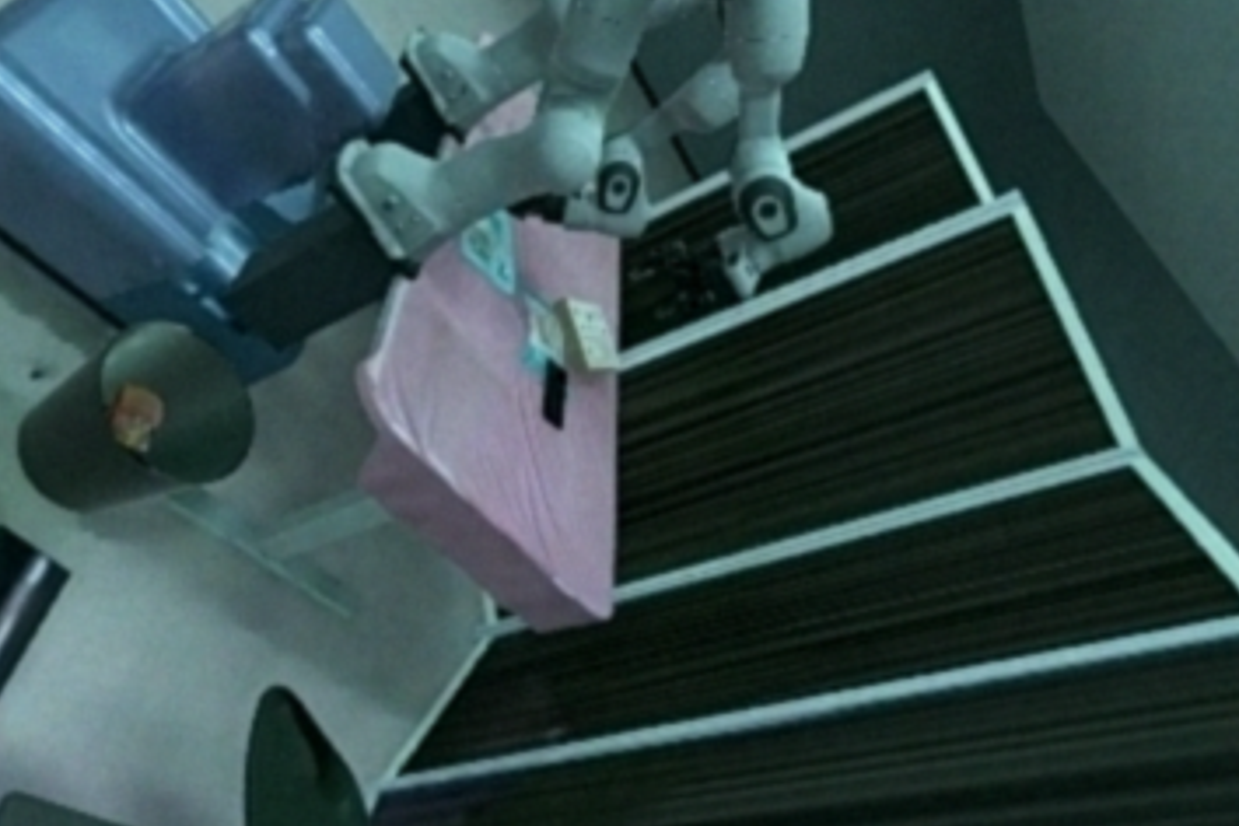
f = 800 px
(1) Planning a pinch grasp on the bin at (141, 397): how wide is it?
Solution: about 0.27 m
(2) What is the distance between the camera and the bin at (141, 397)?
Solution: about 1.44 m
